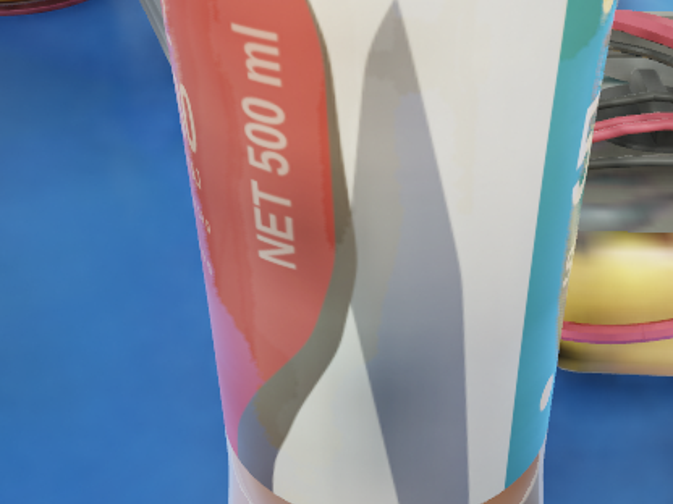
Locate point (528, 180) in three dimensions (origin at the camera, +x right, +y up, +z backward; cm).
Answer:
(2.5, 0.9, -13.1)

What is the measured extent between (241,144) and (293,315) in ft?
0.086

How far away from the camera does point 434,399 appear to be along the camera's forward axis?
148 mm

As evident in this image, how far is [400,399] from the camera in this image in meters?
0.147

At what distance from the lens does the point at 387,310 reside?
0.137 metres

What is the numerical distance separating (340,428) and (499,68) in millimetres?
61

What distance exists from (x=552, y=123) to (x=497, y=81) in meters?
0.013

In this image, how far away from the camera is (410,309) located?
0.137 m

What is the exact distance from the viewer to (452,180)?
0.126 m

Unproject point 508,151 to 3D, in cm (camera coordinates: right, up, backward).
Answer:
(2.1, 1.3, -12.7)

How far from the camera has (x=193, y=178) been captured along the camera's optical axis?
14.8cm

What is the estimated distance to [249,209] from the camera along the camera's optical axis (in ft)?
0.446

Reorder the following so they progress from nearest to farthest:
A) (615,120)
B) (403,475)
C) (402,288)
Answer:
(402,288) < (403,475) < (615,120)

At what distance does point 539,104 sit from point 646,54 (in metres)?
0.194

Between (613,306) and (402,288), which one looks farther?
(613,306)

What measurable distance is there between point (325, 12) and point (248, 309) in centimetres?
5.0

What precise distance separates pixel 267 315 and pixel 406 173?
33 mm

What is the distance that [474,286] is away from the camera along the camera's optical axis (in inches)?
5.41

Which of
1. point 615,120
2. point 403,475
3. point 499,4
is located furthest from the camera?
point 615,120

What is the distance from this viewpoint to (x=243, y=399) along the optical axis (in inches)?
6.39

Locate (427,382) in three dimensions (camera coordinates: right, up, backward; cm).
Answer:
(1.3, -1.9, -14.5)

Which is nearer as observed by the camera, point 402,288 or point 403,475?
point 402,288

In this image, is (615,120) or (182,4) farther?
(615,120)
